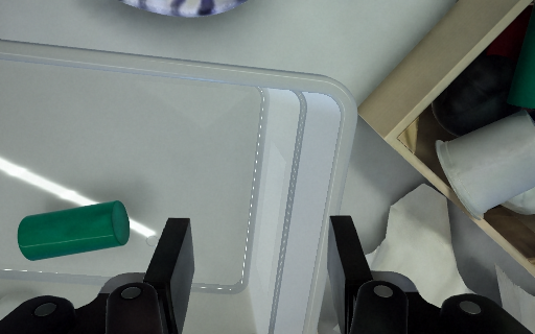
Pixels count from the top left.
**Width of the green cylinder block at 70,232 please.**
28 millimeters

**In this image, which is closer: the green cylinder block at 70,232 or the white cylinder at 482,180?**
the white cylinder

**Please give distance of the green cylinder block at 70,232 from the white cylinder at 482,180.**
236 millimeters

